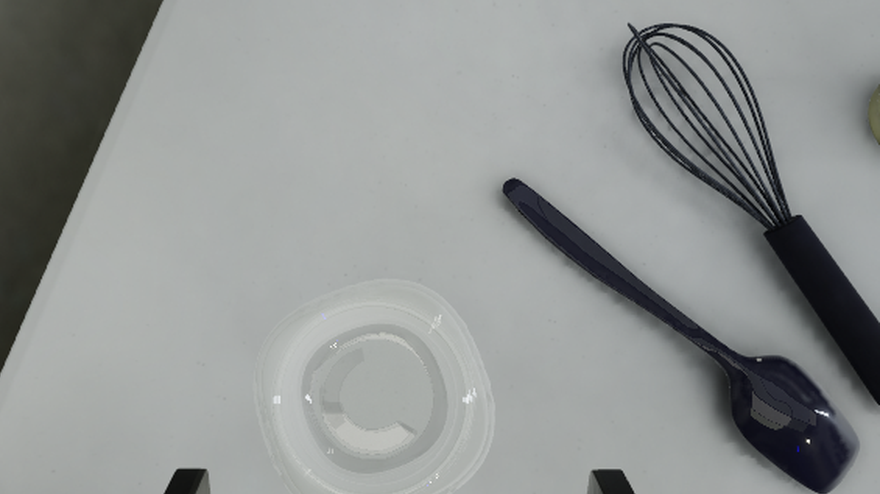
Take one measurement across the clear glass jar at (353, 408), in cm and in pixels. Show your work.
True size ≈ 7.9 cm
Edges: (264, 442), (482, 360)
Size in the image = sqrt((482 - 264)^2 + (442 - 360)^2) = 233 px
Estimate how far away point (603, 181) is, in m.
0.370
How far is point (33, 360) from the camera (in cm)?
34.6
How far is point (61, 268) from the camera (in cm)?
35.6
